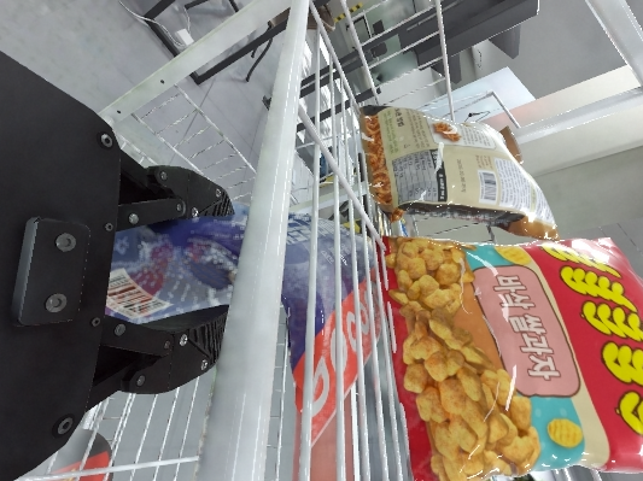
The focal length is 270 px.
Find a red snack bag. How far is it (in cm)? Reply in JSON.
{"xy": [514, 363], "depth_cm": 14.9}
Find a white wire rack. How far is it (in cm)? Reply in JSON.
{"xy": [243, 453], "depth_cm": 4.7}
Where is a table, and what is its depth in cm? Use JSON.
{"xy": [193, 74], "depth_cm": 142.0}
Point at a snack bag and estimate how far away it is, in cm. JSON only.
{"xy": [434, 185], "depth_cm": 22.4}
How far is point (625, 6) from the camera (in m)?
0.232
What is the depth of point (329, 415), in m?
0.113
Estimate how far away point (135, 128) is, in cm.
106.2
